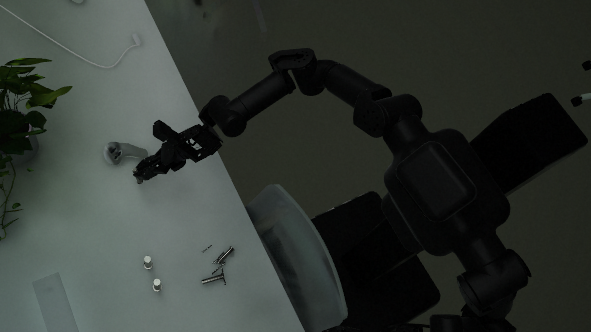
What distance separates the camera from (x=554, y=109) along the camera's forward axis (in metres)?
1.14

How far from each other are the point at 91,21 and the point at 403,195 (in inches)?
50.85

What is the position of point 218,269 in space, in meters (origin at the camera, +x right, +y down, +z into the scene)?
(-0.232, 0.312, 1.513)

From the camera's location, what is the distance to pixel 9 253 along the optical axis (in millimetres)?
1401

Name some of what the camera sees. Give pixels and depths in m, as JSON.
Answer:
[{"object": "grey curved handle", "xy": [111, 156], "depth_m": 1.560}, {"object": "green plant", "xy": [10, 143], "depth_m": 1.377}, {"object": "white strip", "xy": [61, 325], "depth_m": 1.349}]

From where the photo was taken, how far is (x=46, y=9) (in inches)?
69.81

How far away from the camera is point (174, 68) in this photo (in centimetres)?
178.6

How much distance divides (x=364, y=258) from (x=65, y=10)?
1.43 metres

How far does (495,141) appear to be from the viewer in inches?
45.26

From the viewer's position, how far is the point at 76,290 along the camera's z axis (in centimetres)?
139.9

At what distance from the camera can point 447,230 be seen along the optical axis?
1.10 meters

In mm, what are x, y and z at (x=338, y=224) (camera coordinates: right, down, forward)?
(188, 256, 2199)

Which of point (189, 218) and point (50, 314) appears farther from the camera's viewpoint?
point (189, 218)

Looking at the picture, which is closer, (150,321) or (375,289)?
(150,321)

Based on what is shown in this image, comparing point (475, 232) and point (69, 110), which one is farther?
point (69, 110)

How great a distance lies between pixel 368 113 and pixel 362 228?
3.591ft

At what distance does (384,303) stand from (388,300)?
2.3 cm

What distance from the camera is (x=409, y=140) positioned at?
117.1 cm
